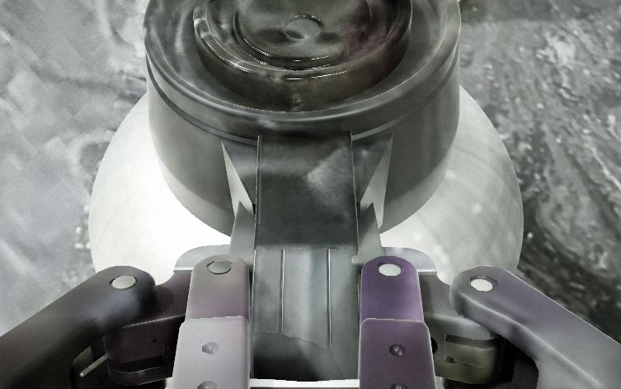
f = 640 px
> Measured from the camera, is the surface at 282,321 farther than the surface at 80,139? Return JSON.
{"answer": false}
> Can you tell how far the surface at 245,151 is from the camera? I need it in cm. Return JSON.
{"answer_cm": 16.2}
> Check which of the surface at 339,133 and the surface at 542,286 is farther from the camera. Return JSON.
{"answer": "surface at 542,286"}
> does the camera sit more than 7 centimetres from the surface at 370,163
Return JSON.
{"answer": true}
